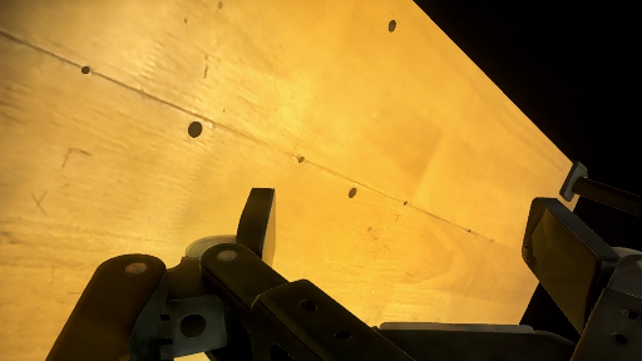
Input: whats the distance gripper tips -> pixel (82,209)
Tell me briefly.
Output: 7.0in from the fingertips.
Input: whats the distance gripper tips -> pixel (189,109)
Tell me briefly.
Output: 6.5in from the fingertips.
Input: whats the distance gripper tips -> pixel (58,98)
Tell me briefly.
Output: 6.8in from the fingertips.
